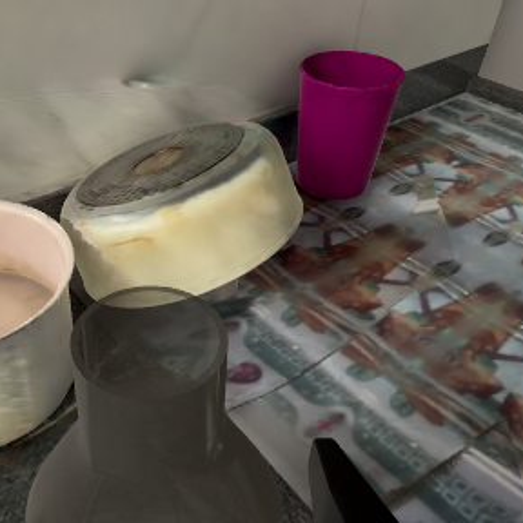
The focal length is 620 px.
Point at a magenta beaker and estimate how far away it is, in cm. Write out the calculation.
Location: (336, 162)
Endpoints: (347, 199), (353, 50)
Apparent span = √((353 - 347)² + (199 - 50)²) = 149 px
Actual span ≈ 15.9 cm
Depth = focal length · actual span / apparent span = 620 · 15.9 / 149 = 66.2 cm
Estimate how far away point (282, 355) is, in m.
0.50
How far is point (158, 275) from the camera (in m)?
0.45
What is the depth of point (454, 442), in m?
0.44
